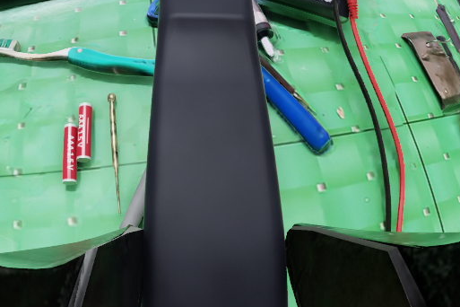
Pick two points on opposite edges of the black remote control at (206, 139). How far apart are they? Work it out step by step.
Real size: about 4.5 cm
Opposite edges: (148, 139), (272, 139)
Size in the image = 272 - 148 = 124 px
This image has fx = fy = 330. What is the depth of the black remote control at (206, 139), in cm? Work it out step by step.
Distance = focal length * real size / size in the image = 330 * 4.5 / 124 = 12.0 cm
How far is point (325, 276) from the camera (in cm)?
6.9
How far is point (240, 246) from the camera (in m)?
0.096
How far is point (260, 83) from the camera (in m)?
0.131
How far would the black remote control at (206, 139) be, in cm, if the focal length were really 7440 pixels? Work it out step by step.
Distance = focal length * real size / size in the image = 7440 * 4.5 / 124 = 270.0 cm
